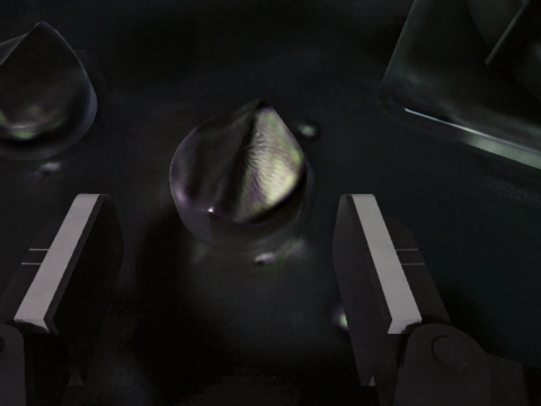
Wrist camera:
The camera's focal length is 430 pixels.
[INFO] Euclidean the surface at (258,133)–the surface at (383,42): 93 mm
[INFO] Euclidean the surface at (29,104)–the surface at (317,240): 113 mm
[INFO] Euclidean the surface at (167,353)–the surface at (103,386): 21 mm
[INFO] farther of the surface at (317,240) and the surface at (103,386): The surface at (317,240)
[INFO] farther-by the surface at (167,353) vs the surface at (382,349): 54 mm
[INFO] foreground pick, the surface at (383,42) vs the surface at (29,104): The surface at (29,104)
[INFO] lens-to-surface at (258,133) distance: 140 mm
